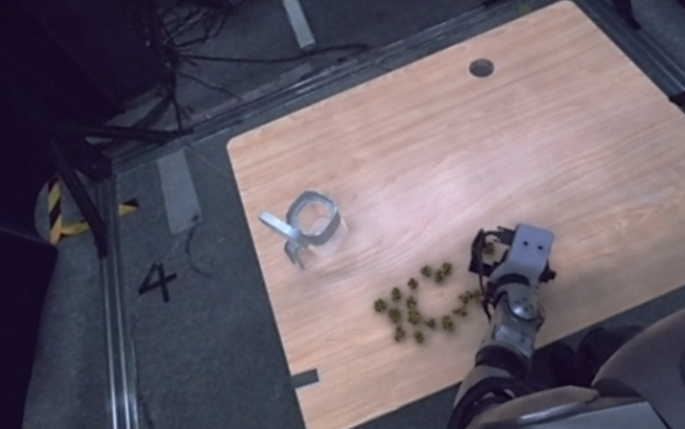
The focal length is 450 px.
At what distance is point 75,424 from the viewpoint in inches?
54.85

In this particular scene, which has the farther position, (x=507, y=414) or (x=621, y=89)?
(x=621, y=89)

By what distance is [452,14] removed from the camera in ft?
5.983

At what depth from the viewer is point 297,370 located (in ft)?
2.362

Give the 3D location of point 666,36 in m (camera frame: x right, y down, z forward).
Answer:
(1.188, -0.653, 1.585)

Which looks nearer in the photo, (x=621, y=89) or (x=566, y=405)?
(x=566, y=405)

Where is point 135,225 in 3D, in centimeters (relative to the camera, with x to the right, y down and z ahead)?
(-75.7, 3.4, 166.3)

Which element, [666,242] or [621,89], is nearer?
[666,242]

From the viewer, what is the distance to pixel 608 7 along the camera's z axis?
5.464 ft

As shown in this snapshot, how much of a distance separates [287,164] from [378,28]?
4.038 feet

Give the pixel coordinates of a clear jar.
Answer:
(316,229)

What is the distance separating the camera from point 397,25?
1.854 meters

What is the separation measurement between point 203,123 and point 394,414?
1269 mm

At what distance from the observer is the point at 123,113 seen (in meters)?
1.908

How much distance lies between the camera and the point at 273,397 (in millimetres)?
742

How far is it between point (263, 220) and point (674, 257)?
623 millimetres

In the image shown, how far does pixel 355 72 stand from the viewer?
69.58 inches

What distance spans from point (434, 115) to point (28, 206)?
1.657m
